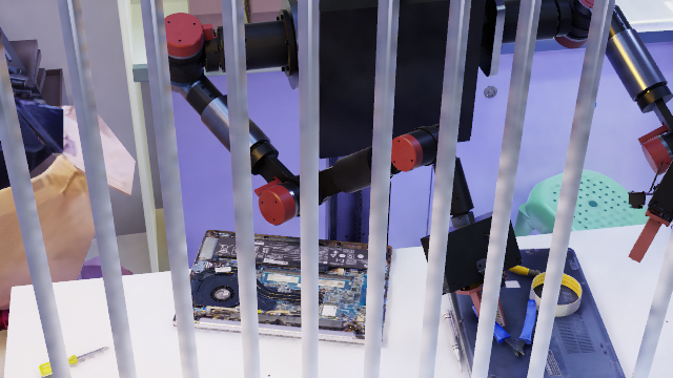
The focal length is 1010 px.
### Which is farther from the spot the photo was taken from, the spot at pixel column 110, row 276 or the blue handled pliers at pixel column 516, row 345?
The blue handled pliers at pixel column 516, row 345.

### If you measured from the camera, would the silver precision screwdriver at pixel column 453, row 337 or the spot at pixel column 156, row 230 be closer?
The silver precision screwdriver at pixel column 453, row 337.

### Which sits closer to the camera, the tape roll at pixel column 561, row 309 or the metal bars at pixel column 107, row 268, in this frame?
The metal bars.

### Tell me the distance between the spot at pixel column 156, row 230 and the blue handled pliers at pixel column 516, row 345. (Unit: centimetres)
192 cm.

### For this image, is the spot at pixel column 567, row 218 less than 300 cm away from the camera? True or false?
True.

